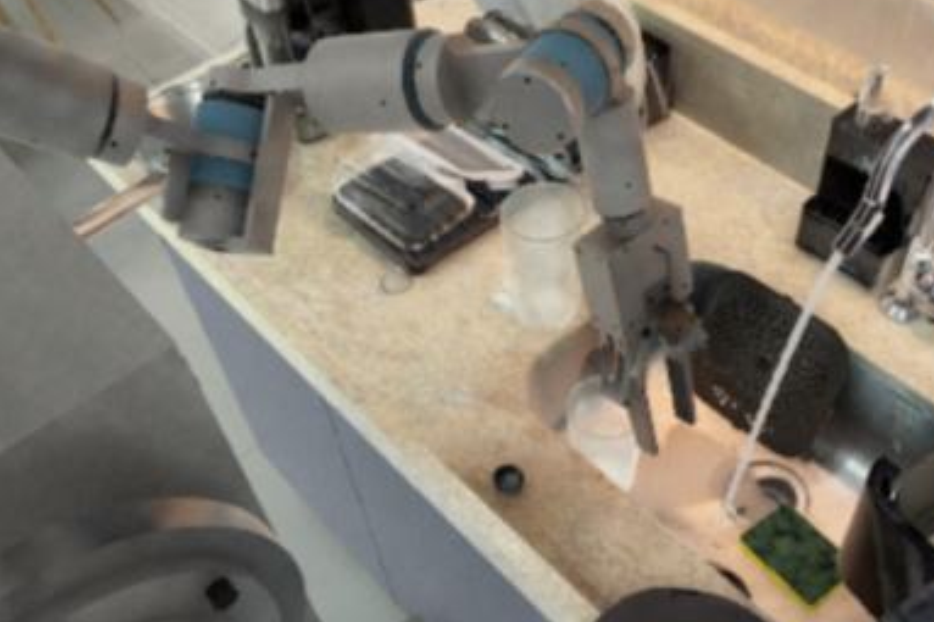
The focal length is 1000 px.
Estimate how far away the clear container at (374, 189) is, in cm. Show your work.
Actual span ≈ 15.2 cm
Edge pixels: (348, 151), (451, 228)
Span in the image = √((451 − 348)² + (228 − 151)²) = 129 px
Depth = focal length × actual span / span in the image = 1000 × 15.2 / 129 = 117.8 cm
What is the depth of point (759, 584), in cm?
104.9
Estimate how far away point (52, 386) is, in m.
0.323
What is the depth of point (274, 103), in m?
0.787
